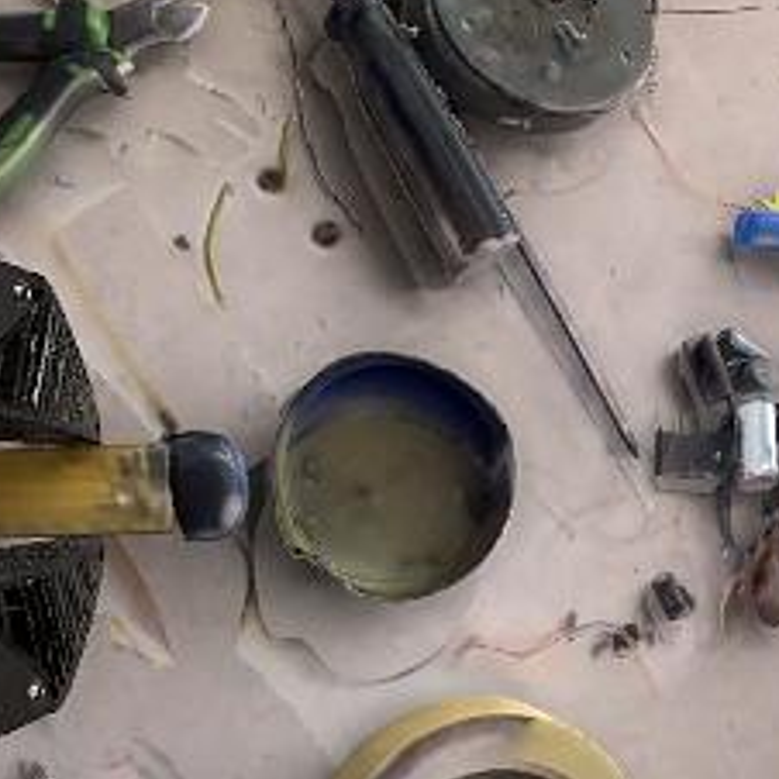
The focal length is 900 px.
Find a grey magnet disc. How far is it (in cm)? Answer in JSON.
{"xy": [494, 1], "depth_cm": 22.7}
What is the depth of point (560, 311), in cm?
25.4
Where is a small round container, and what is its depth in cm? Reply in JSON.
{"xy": [342, 477], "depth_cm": 23.5}
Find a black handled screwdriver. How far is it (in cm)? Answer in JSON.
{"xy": [373, 63], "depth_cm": 22.1}
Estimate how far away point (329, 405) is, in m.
0.233
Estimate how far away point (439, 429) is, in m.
0.243
